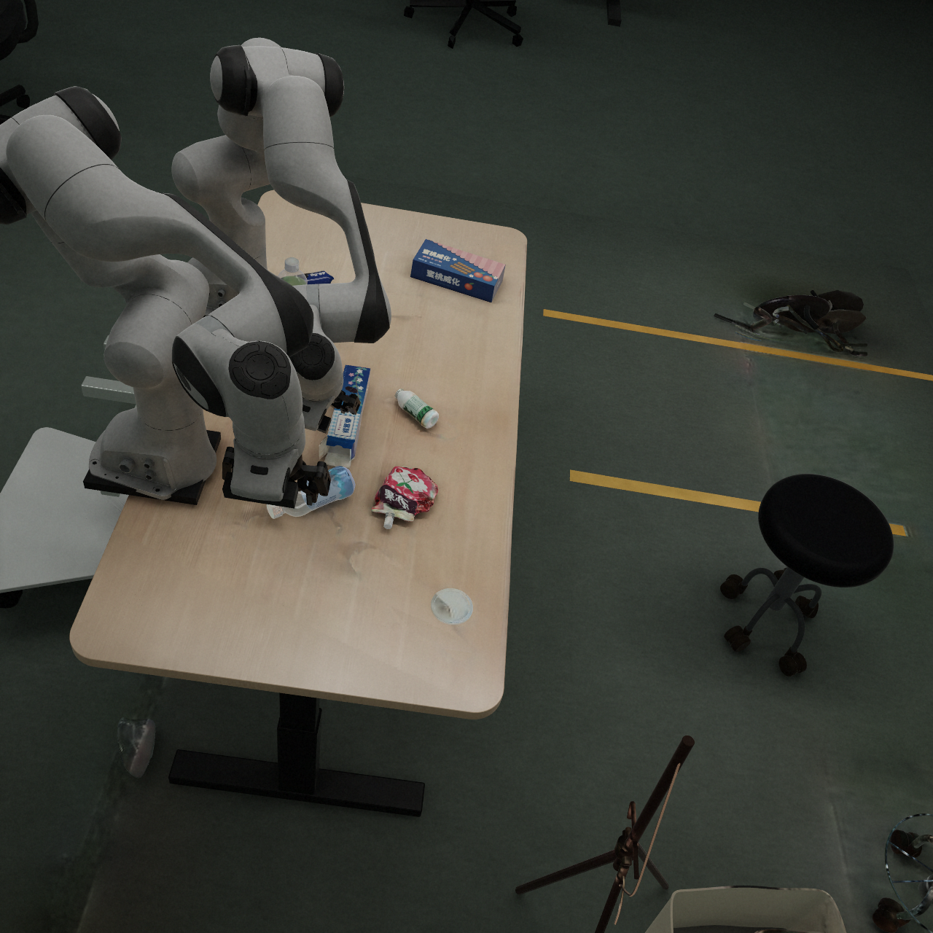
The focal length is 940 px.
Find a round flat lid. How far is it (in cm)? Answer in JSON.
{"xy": [446, 611], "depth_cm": 162.4}
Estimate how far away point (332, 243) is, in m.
2.30
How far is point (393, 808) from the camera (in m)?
2.06
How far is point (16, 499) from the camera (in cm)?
229.5
